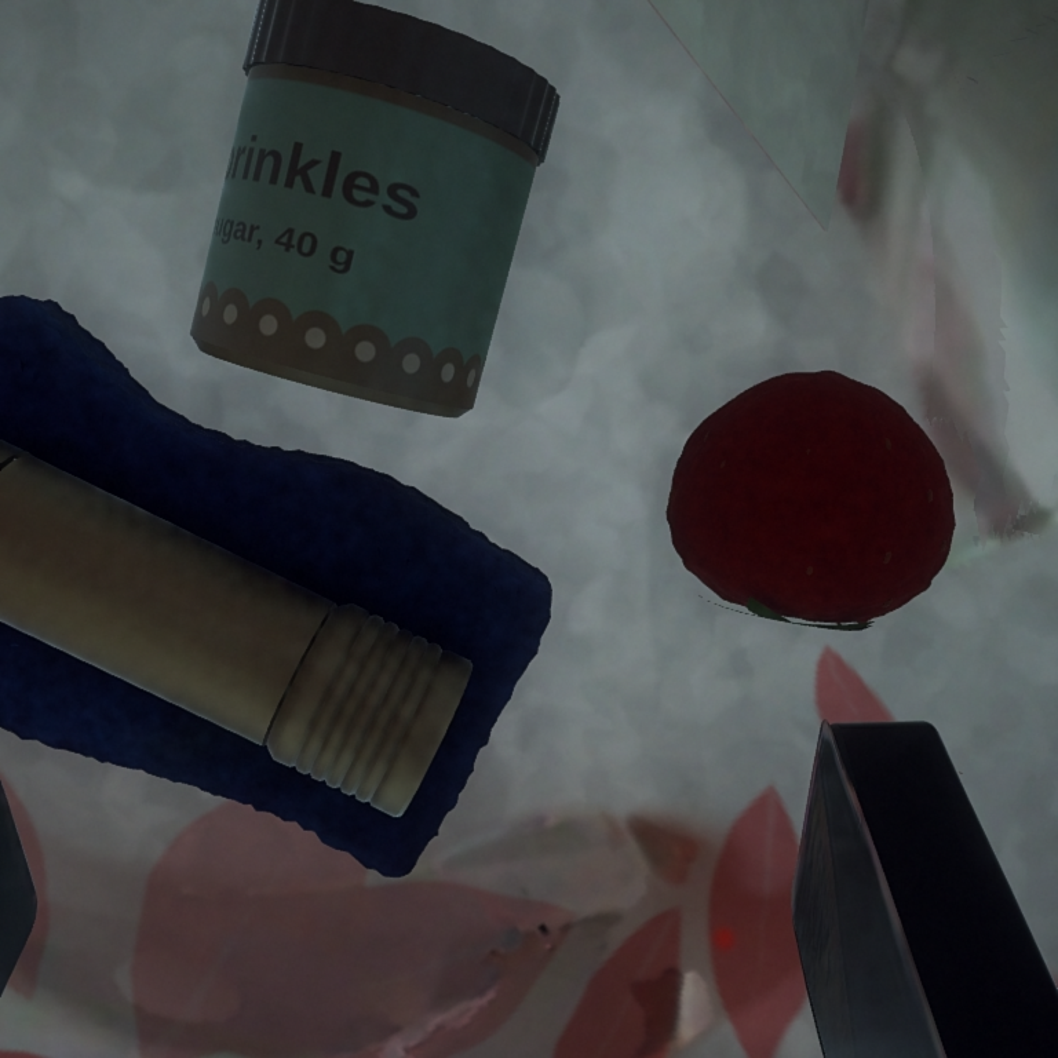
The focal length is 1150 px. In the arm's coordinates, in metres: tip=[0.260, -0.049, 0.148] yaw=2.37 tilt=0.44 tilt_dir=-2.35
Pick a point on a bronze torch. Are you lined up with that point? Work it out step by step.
Bronze torch: pixel (112, 586)
Going straight down, the gripper lands at: (473, 568)
Gap right in the image ≈ -0.053 m
Gap up in the image ≈ 0.001 m
Image right, in the arm's axes = (cos(yaw), sin(yaw)) = (cos(2.37), sin(2.37)) = (-0.717, 0.697)
Image up, in the arm's axes = (-sin(yaw), cos(yaw)) = (-0.697, -0.717)
Move = gap right × image right + gap up × image up = -0.053 × (-0.717, 0.697) + 0.001 × (-0.697, -0.717) = (0.037, -0.038) m
Target = tip + move = (0.260, -0.049) + (0.037, -0.038) = (0.297, -0.087) m
Length of the move = √(0.037² + (-0.038)²) = 0.053 m
Lined up (within 0.02 m)? 0.053 ≥ 0.02, so no
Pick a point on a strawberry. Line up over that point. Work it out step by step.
Strawberry: pixel (865, 522)
Going straight down, the gripper lands at: (473, 568)
Gap right in the image ≈ 0.059 m
Gap up in the image ≈ 0.011 m
Image right, in the arm's axes = (cos(yaw), sin(yaw)) = (cos(2.37), sin(2.37)) = (-0.717, 0.697)
Image up, in the arm's axes = (-sin(yaw), cos(yaw)) = (-0.697, -0.717)
Move = gap right × image right + gap up × image up = 0.059 × (-0.717, 0.697) + 0.011 × (-0.697, -0.717) = (-0.050, 0.033) m
Target = tip + move = (0.260, -0.049) + (-0.050, 0.033) = (0.210, -0.016) m
Length of the move = √((-0.050)² + 0.033²) = 0.060 m
Already lined up (within 0.02 m)? 0.060 ≥ 0.02, so no
